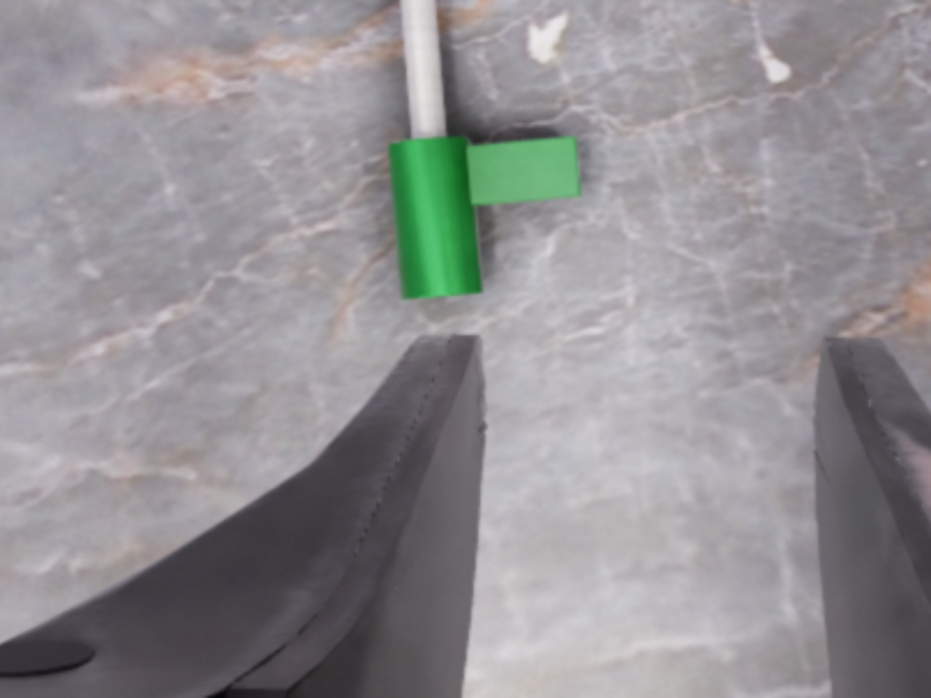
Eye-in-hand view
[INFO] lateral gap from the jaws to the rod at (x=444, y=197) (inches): left: 1.5
